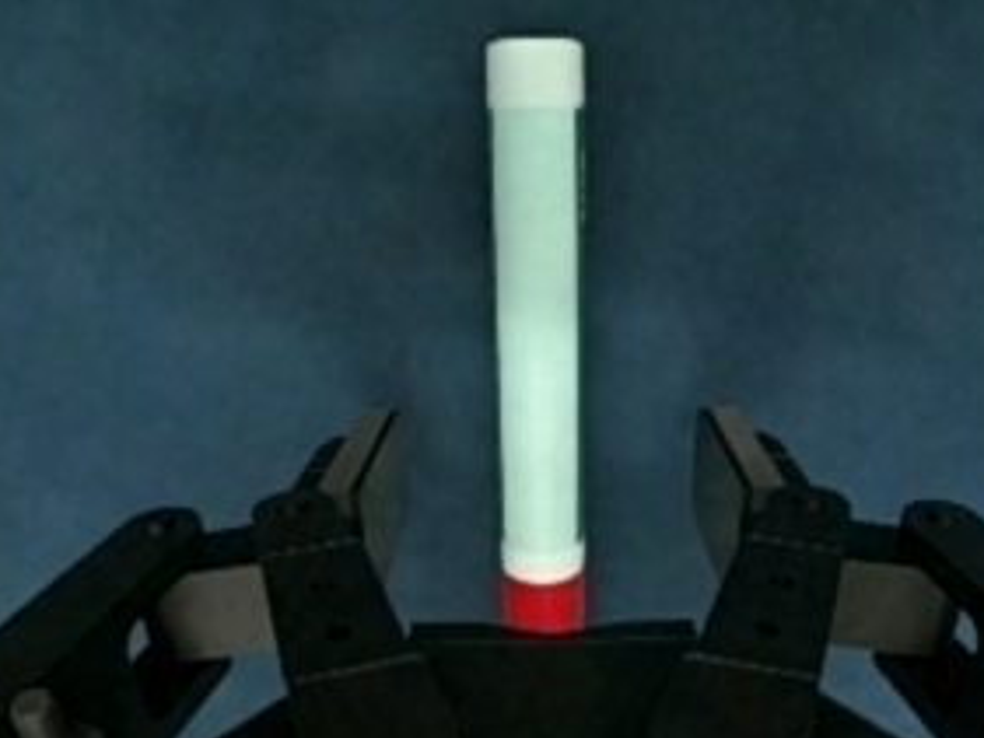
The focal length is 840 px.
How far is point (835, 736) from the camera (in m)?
0.07
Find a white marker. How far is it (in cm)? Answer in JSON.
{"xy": [541, 375], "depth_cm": 15.2}
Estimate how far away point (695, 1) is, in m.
0.14
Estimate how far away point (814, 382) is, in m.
0.17
